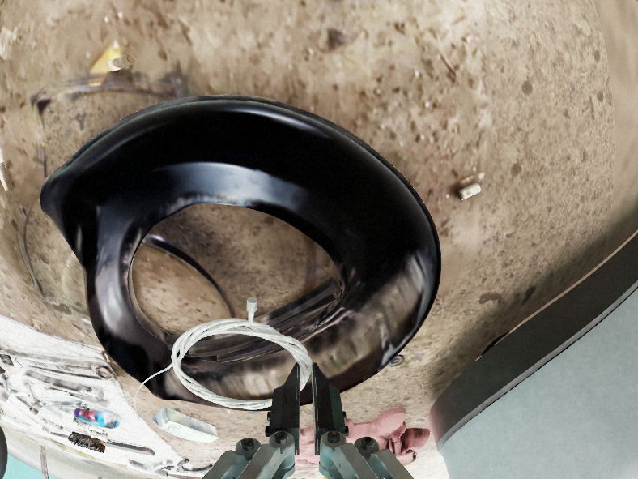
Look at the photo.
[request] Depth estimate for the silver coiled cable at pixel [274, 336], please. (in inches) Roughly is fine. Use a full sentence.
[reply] The z-distance from the camera to the silver coiled cable at pixel [274, 336] is 6 inches.
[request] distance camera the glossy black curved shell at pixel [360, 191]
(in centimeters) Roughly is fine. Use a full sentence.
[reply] The camera sees the glossy black curved shell at pixel [360, 191] at a depth of 18 centimeters.
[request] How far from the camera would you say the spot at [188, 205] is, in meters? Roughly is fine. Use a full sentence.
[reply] Looking through the camera, the spot at [188, 205] is about 0.17 meters away.
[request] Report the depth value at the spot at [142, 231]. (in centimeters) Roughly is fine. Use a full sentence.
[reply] From the viewpoint of this photo, the spot at [142, 231] is 18 centimeters away.
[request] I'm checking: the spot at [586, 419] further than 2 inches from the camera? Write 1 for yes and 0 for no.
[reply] 1
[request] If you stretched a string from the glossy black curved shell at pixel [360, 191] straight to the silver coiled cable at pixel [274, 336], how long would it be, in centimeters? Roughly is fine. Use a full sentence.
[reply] A string stretched from the glossy black curved shell at pixel [360, 191] to the silver coiled cable at pixel [274, 336] would measure 10 centimeters.
